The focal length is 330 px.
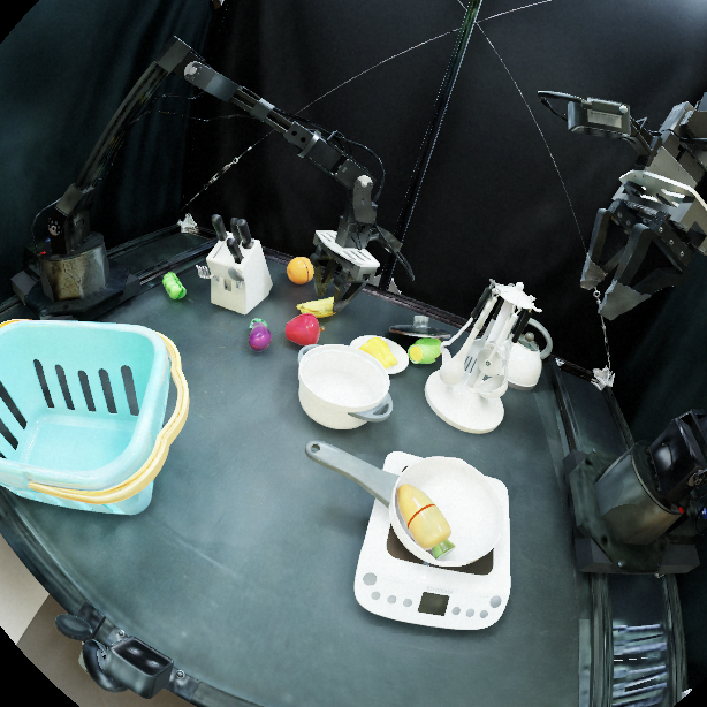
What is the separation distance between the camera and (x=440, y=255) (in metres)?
0.648

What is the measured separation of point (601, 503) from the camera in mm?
303

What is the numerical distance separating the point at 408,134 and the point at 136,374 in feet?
2.001

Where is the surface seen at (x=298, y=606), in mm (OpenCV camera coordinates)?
(-53, 225, 230)

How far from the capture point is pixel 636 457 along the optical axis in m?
0.282

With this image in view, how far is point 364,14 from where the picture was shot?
405 millimetres

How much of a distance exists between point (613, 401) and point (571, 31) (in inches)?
31.54

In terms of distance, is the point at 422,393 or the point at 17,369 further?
the point at 422,393

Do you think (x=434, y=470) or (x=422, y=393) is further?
(x=422, y=393)

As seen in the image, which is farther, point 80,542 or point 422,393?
point 422,393

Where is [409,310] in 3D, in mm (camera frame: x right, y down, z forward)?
(124, -96, 715)

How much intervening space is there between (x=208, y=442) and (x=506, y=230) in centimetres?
63.0

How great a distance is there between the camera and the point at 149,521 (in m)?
0.251

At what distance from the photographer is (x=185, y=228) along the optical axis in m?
0.792

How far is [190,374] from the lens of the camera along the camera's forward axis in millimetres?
417

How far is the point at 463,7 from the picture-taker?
344mm

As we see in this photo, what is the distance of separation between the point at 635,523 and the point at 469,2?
87.3cm
